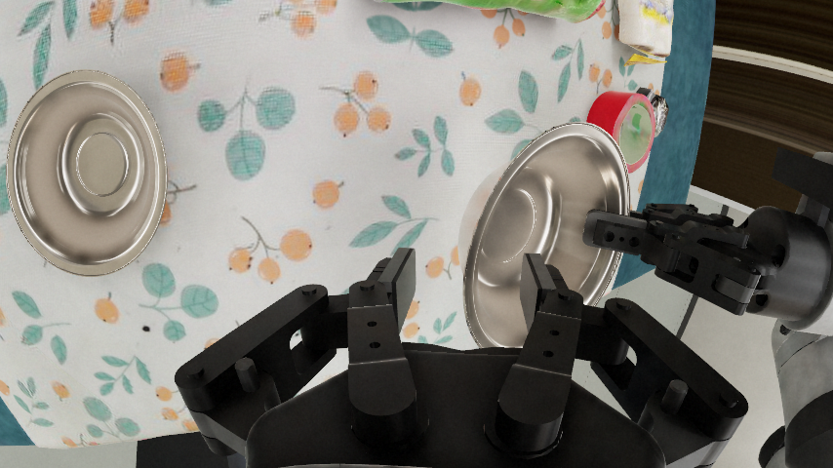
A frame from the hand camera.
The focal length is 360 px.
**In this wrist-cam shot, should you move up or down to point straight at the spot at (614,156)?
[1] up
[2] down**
1

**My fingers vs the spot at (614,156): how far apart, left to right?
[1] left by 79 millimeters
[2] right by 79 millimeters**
2

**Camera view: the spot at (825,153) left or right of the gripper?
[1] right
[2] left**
1

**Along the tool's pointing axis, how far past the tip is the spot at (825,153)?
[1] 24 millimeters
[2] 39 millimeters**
2

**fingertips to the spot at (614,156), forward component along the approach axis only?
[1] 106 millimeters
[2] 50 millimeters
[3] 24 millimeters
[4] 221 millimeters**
2

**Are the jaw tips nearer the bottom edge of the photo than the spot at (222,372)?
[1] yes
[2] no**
2

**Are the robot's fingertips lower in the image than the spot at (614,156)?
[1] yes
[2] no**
1

